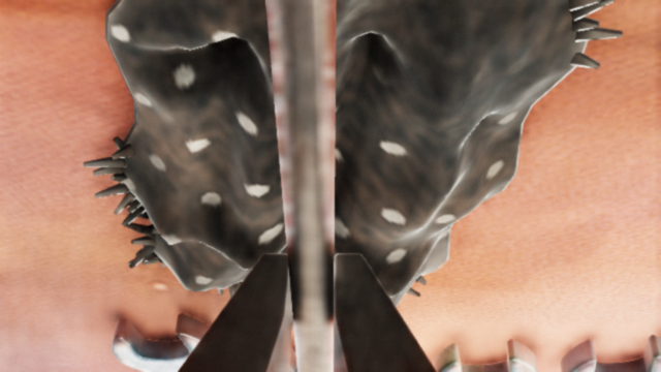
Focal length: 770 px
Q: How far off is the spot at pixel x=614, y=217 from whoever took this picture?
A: Approx. 0.153 metres.
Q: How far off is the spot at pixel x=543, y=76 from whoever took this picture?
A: Approx. 0.108 metres.
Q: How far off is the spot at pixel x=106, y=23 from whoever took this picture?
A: Approx. 0.107 metres.
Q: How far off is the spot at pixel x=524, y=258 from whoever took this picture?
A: Approx. 0.166 metres.
